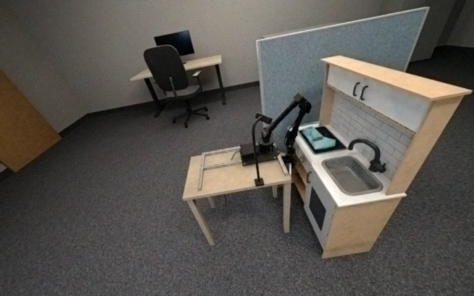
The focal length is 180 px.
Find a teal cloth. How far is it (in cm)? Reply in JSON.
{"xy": [318, 140], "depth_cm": 105.7}
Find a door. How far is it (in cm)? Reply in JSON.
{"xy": [316, 206], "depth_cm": 96.5}
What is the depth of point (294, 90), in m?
1.260
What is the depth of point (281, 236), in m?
1.181
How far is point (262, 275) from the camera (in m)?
1.022
